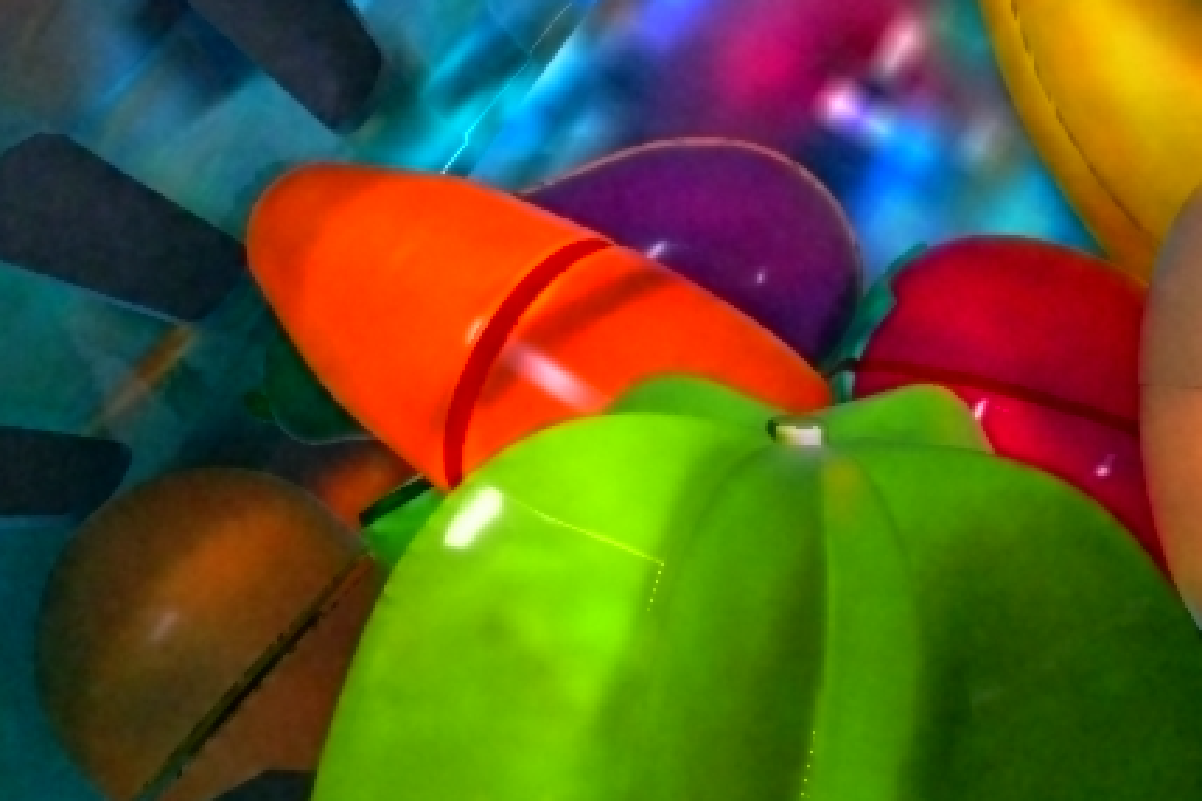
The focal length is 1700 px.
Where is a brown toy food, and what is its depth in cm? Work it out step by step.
Position in the image: (113, 667)
Edges: (49, 730), (281, 478)
Size in the image = sqrt((281 - 49)**2 + (730 - 478)**2) = 343 px
True size ~ 3.9 cm
Depth = focal length * true size / size in the image = 1700 * 3.9 / 343 = 19.3 cm
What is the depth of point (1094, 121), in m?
0.21
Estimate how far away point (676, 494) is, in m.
0.09
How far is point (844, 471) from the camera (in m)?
0.09
